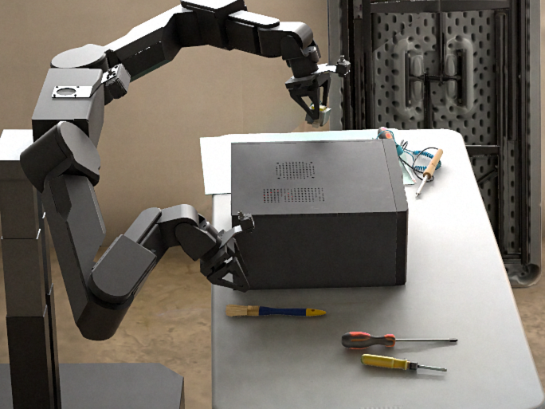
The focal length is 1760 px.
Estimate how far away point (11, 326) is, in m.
3.715
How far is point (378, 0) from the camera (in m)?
4.907
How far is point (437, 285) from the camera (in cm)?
360.6
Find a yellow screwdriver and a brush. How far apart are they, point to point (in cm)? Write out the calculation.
Yellow screwdriver: at (409, 365), depth ≈ 330.6 cm
Brush: at (246, 310), depth ≈ 348.4 cm
Gap in the image plane ≈ 33.0 cm
Depth gap = 348.4 - 330.6 = 17.8 cm
Straight-line distance = √(gap in the image plane² + depth gap²) = √(33.0² + 17.8²) = 37.5 cm
